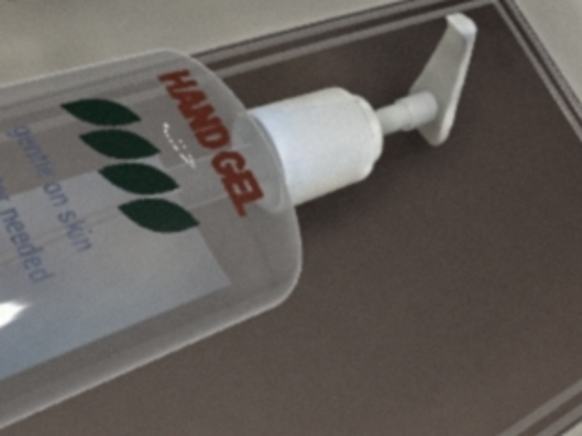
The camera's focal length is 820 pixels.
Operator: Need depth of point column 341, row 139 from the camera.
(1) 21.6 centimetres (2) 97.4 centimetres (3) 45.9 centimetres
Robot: 1
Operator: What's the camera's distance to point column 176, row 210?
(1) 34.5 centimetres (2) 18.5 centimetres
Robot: 2
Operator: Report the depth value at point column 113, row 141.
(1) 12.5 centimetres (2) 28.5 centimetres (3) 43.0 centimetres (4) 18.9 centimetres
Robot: 4
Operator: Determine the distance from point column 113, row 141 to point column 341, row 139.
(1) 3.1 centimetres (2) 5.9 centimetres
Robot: 2
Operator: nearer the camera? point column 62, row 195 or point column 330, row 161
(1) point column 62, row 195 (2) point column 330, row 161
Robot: 1
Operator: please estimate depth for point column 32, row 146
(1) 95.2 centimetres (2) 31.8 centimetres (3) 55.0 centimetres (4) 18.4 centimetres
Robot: 4
